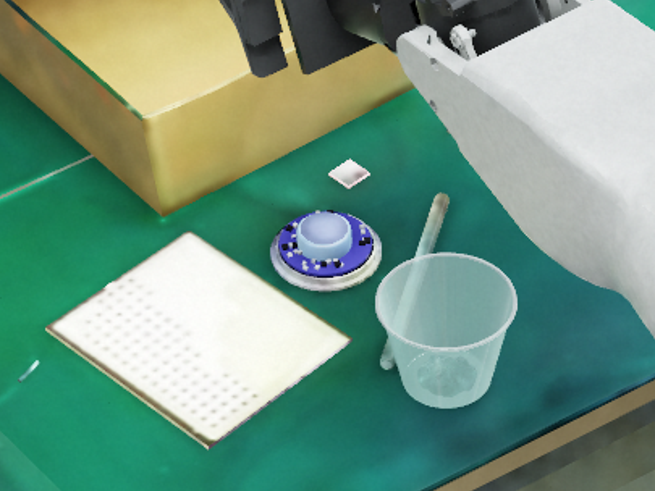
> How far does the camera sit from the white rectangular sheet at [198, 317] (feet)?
roughly 9.1 feet
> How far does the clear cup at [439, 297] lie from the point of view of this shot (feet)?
roughly 8.9 feet
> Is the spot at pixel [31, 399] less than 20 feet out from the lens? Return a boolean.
true
